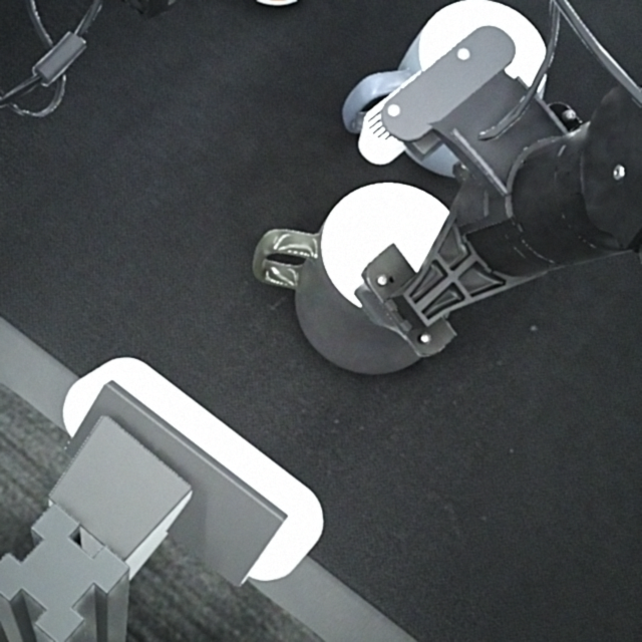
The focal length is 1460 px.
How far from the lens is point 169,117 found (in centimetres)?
93.7

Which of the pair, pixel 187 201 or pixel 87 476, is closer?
pixel 87 476

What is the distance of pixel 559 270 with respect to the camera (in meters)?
0.936

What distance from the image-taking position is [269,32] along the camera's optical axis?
3.184ft

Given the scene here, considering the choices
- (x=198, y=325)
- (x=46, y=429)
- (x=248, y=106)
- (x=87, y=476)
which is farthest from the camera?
(x=46, y=429)

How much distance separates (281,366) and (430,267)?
21.4 centimetres

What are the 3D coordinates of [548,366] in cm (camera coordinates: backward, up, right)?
(-91.1, -2.8, 14.2)

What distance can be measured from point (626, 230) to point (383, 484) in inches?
13.60

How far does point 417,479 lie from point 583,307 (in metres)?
0.160

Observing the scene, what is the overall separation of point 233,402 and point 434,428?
0.123m

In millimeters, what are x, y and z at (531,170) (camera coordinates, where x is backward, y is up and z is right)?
(-643, 66, 92)

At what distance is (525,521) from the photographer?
2.862 ft

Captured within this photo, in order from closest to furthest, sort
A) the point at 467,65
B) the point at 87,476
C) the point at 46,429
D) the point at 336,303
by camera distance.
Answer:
the point at 87,476 → the point at 467,65 → the point at 336,303 → the point at 46,429

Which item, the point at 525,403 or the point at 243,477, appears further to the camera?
the point at 525,403

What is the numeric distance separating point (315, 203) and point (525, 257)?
0.923 feet

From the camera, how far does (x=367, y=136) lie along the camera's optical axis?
0.663 metres

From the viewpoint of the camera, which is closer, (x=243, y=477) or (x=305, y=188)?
(x=243, y=477)

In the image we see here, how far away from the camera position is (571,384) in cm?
90.8

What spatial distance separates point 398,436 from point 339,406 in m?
0.040

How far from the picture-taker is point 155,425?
1.465 ft

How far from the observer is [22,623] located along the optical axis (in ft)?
1.504

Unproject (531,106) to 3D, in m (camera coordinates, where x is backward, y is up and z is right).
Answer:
(-0.668, 0.098, 0.096)

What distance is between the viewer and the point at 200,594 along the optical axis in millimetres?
1579
